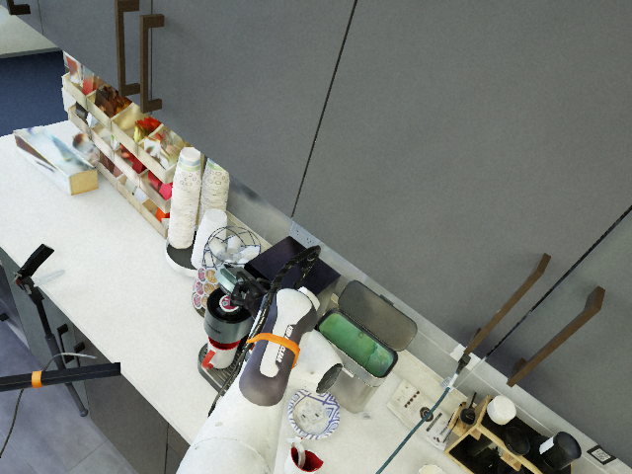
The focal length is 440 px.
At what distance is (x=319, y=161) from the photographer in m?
0.823

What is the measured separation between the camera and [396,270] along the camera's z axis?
2.700 ft

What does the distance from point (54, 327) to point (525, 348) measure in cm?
147.9

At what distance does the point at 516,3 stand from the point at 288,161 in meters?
0.472

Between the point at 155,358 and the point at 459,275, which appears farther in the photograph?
the point at 155,358

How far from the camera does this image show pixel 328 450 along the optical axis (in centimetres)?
120.2

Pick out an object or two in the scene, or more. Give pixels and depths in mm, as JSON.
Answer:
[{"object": "small white jar", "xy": [503, 415], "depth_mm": 1150}, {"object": "black container", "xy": [549, 454], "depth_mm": 1102}, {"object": "long box", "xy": [39, 138], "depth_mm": 1720}]

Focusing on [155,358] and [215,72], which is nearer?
[215,72]

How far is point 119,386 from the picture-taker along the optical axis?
1338 millimetres

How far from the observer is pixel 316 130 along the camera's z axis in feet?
2.612

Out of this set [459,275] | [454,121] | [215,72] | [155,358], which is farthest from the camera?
[155,358]

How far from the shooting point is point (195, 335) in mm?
1351

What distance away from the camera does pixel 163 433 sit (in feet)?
4.188

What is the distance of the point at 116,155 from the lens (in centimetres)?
159.7

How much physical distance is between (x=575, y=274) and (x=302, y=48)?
55.5 cm

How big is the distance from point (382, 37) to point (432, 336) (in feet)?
3.025

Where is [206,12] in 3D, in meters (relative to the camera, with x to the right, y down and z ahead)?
(-0.208, -0.429, 0.831)

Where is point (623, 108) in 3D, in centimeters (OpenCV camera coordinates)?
(36.1, -15.1, 51.1)
